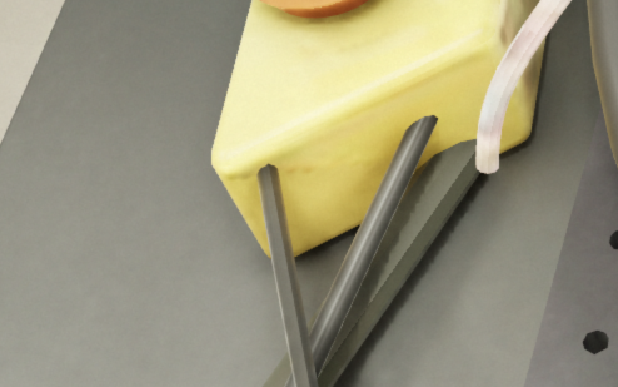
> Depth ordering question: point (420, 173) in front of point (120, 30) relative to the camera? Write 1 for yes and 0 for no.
1
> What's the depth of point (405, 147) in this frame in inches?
17 in or so.
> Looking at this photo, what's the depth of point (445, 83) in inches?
The depth is 17 in.
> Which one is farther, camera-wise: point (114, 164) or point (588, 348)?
I'd go with point (114, 164).
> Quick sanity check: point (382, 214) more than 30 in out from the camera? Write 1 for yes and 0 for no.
0
